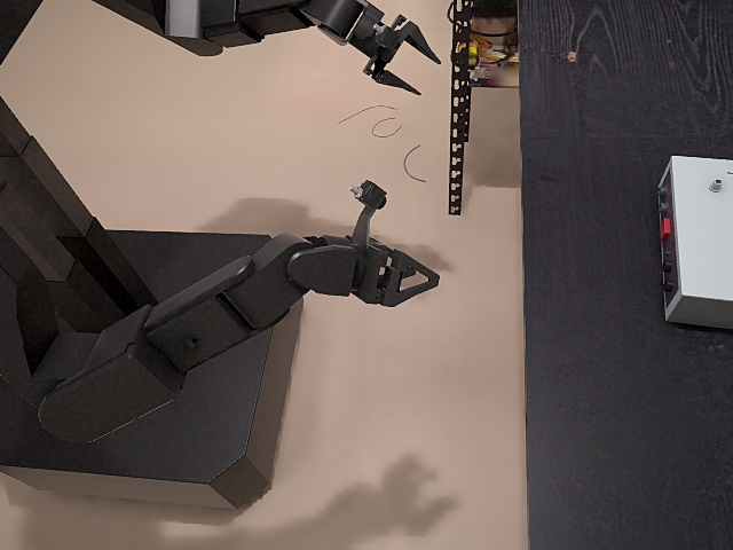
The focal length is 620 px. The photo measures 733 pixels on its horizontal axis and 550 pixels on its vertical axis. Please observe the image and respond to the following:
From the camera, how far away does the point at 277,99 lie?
2162mm

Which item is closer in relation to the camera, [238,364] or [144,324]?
[144,324]

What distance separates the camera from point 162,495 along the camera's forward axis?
52.62 inches

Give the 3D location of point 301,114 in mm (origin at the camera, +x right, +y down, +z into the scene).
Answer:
(-221, -550, 2108)

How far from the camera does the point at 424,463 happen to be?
4.658 ft

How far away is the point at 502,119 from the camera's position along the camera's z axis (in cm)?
200.2

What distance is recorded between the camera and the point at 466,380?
1.520 metres

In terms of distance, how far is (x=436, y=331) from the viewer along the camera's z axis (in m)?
1.603

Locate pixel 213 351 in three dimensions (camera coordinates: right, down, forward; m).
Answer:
(-0.178, 0.089, 0.717)

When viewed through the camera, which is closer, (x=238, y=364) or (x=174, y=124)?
(x=238, y=364)

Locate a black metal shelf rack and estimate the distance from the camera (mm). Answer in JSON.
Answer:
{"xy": [459, 77], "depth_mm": 1395}

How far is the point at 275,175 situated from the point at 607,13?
115.8 cm

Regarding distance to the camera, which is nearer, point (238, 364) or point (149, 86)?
point (238, 364)

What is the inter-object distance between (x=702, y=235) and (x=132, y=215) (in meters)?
1.656

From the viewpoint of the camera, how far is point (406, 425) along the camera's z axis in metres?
1.473

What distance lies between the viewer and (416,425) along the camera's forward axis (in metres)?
1.470

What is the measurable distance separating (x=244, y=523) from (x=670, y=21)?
4.262ft

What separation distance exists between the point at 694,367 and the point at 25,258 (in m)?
0.759
